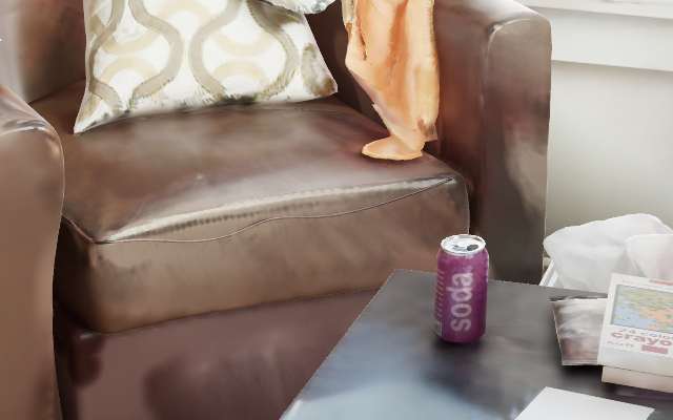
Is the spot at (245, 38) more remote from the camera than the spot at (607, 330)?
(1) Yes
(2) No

(1) Yes

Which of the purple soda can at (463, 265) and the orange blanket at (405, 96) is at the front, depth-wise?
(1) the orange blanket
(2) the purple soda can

(2) the purple soda can

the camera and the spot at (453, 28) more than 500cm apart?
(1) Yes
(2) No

(2) No

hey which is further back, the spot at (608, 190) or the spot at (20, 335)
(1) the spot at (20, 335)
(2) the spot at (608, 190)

(2) the spot at (608, 190)

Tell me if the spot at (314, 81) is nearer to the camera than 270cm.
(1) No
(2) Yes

(1) No

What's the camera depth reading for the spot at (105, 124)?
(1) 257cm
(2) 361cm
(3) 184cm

(2) 361cm

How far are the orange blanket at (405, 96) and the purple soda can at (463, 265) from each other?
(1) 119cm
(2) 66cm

(2) 66cm

